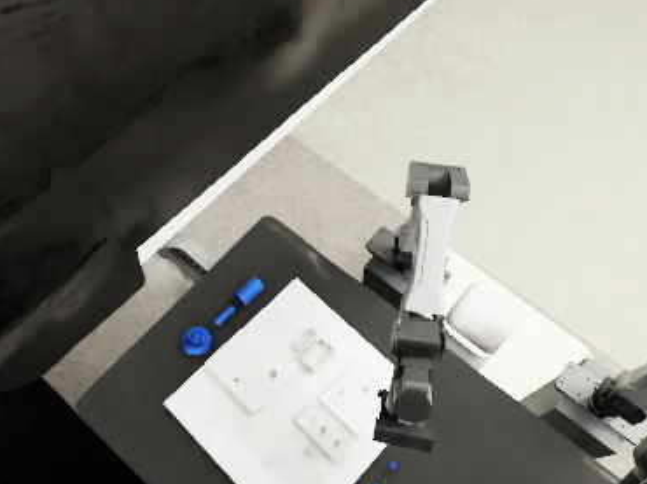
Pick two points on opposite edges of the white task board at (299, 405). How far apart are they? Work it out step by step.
Actual size ~ 38.4 cm
Opposite edges: (229, 476), (366, 340)
Apparent size = sqrt((366 - 229)**2 + (476 - 340)**2) = 193 px
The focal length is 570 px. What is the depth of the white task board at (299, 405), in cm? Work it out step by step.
Depth = focal length * actual size / apparent size = 570 * 38.4 / 193 = 113.4 cm
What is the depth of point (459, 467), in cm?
110.9
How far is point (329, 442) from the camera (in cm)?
111.3
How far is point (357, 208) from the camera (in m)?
2.45
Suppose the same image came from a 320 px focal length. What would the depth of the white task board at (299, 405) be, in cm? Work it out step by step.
Depth = focal length * actual size / apparent size = 320 * 38.4 / 193 = 63.7 cm
